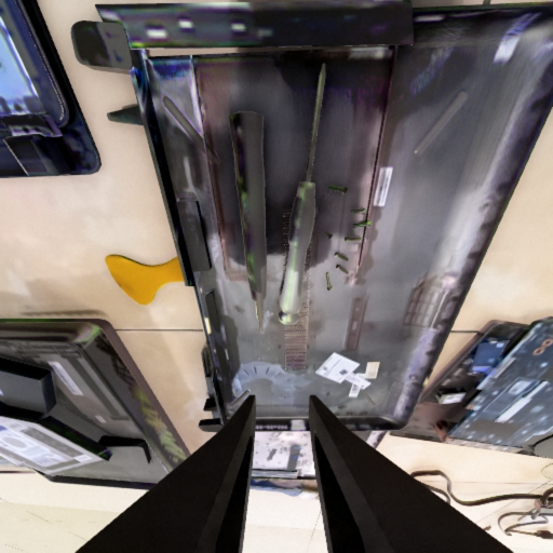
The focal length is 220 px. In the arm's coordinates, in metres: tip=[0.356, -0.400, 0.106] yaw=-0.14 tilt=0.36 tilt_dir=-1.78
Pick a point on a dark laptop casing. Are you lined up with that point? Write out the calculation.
Dark laptop casing: pixel (122, 352)
Spot straight below the gripper: (282, 309)
Offset right in the picture ≈ -0.169 m
Offset up in the picture ≈ -0.080 m
Picture right, in the arm's axes = (cos(yaw), sin(yaw)) = (cos(-0.14), sin(-0.14)) = (0.990, -0.140)
Picture up, in the arm's axes = (-sin(yaw), cos(yaw)) = (0.140, 0.990)
Move = offset right × picture right + offset up × picture up = -0.169 × (0.990, -0.140) + (-0.080) × (0.140, 0.990) = (-0.179, -0.056) m
Goal = tip + move = (0.356, -0.400) + (-0.179, -0.056) = (0.177, -0.456) m
Distance to move = √((-0.179)² + (-0.056)²) = 0.188 m
Lined up (within 0.02 m)? 0.188 ≥ 0.02, so no
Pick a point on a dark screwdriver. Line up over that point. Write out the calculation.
Dark screwdriver: pixel (248, 161)
Spot straight below the gripper: (282, 309)
Offset right in the picture ≈ -0.020 m
Offset up in the picture ≈ 0.100 m
Picture right, in the arm's axes = (cos(yaw), sin(yaw)) = (cos(-0.14), sin(-0.14)) = (0.990, -0.140)
Picture up, in the arm's axes = (-sin(yaw), cos(yaw)) = (0.140, 0.990)
Move = offset right × picture right + offset up × picture up = -0.020 × (0.990, -0.140) + 0.100 × (0.140, 0.990) = (-0.006, 0.102) m
Goal = tip + move = (0.356, -0.400) + (-0.006, 0.102) = (0.350, -0.298) m
Distance to move = √((-0.006)² + 0.102²) = 0.102 m
Lined up already (within 0.02 m)? 0.102 ≥ 0.02, so no
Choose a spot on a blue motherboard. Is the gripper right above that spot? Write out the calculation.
Blue motherboard: pixel (497, 412)
Spot straight below the gripper: (282, 309)
Offset right in the picture ≈ 0.249 m
Offset up in the picture ≈ -0.156 m
Picture right, in the arm's axes = (cos(yaw), sin(yaw)) = (cos(-0.14), sin(-0.14)) = (0.990, -0.140)
Picture up, in the arm's axes = (-sin(yaw), cos(yaw)) = (0.140, 0.990)
Move = offset right × picture right + offset up × picture up = 0.249 × (0.990, -0.140) + (-0.156) × (0.140, 0.990) = (0.225, -0.189) m
Goal = tip + move = (0.356, -0.400) + (0.225, -0.189) = (0.581, -0.589) m
Distance to move = √(0.225² + (-0.189)²) = 0.294 m
Lined up (within 0.02 m)? 0.294 ≥ 0.02, so no
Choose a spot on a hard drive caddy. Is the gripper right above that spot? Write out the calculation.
Hard drive caddy: pixel (53, 455)
Spot straight below the gripper: (282, 309)
Offset right in the picture ≈ -0.278 m
Offset up in the picture ≈ -0.217 m
Picture right, in the arm's axes = (cos(yaw), sin(yaw)) = (cos(-0.14), sin(-0.14)) = (0.990, -0.140)
Picture up, in the arm's axes = (-sin(yaw), cos(yaw)) = (0.140, 0.990)
Move = offset right × picture right + offset up × picture up = -0.278 × (0.990, -0.140) + (-0.217) × (0.140, 0.990) = (-0.306, -0.176) m
Goal = tip + move = (0.356, -0.400) + (-0.306, -0.176) = (0.050, -0.576) m
Distance to move = √((-0.306)² + (-0.176)²) = 0.353 m
Lined up (within 0.02 m)? 0.353 ≥ 0.02, so no
